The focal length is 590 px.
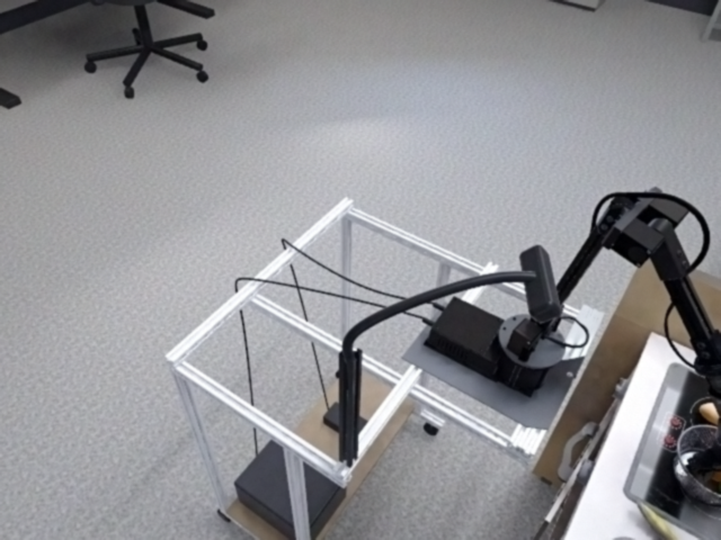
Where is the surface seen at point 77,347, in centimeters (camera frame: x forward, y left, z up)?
(180.5, 87.3, -23.8)

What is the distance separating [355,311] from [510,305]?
20.62 inches

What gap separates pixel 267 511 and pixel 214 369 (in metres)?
0.57

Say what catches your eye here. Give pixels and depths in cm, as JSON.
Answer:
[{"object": "grey mesh basket", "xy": [697, 493], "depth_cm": 79.6}, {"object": "oven door", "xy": [566, 476], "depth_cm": 99.3}, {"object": "yellow green utensil", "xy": [660, 532], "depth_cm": 76.7}]

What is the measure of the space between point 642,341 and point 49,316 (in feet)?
5.66

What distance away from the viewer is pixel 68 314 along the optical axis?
1.90 m

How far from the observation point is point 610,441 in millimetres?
876

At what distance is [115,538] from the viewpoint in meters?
1.41

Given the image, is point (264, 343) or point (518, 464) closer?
point (518, 464)

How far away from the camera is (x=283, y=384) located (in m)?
1.73

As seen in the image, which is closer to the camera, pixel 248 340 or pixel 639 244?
pixel 639 244

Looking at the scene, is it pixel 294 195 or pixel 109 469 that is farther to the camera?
pixel 294 195

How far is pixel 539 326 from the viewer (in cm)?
85.6

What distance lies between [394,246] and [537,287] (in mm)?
1564

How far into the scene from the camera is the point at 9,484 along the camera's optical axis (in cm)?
149.8

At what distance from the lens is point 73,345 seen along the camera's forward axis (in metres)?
1.81

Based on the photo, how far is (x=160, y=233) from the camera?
217.8 centimetres

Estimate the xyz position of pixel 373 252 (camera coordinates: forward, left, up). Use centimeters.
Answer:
(213.4, -4.7, 6.4)
